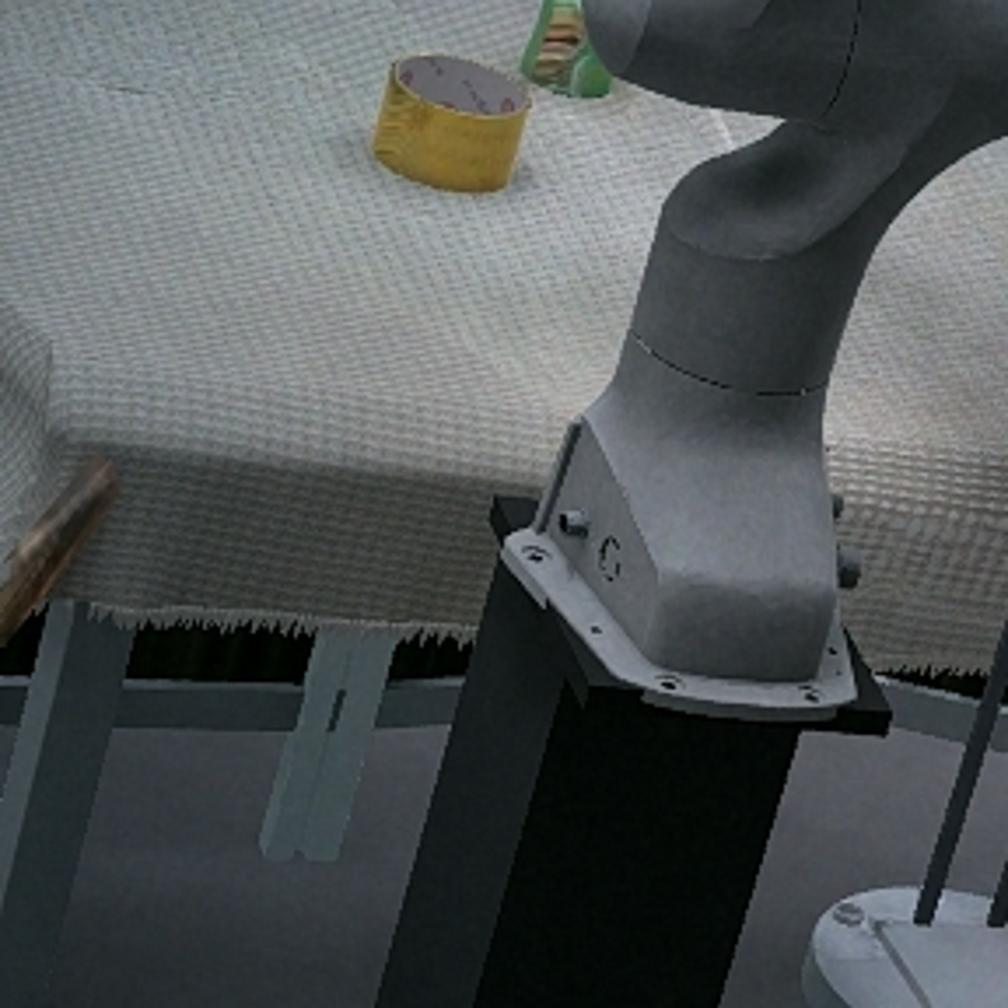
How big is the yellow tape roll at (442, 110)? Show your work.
Real size: about 8.5 cm
Opposite edges: (381, 106), (520, 141)
Size in the image = sqrt((520 - 381)^2 + (141 - 106)^2) = 143 px
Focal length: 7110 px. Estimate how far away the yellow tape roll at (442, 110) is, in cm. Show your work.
Depth = focal length * real size / size in the image = 7110 * 8.5 / 143 = 422.6 cm
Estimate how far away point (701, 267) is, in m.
3.698
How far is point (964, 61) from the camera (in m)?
3.655
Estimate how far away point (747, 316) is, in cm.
370.0
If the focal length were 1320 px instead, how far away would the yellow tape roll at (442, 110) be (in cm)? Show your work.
Depth = focal length * real size / size in the image = 1320 * 8.5 / 143 = 78.5 cm
